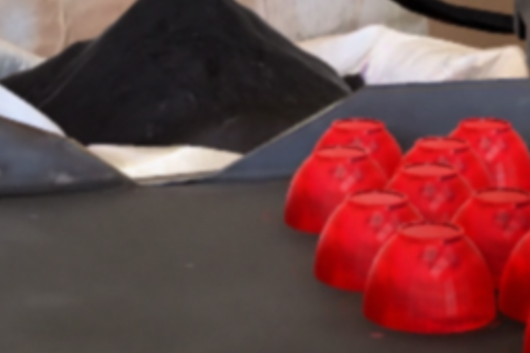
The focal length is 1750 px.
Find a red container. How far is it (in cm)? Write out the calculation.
Position in the image: (411, 265)
Endpoints: (369, 276), (490, 276)
Size in the image = 490 - 369 = 121 px
Physical size ~ 3.7 cm
Distance = focal length * physical size / size in the image = 1750 * 3.7 / 121 = 53.5 cm
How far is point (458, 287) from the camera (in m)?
0.528
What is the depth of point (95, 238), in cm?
62.4
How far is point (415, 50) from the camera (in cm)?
98.2
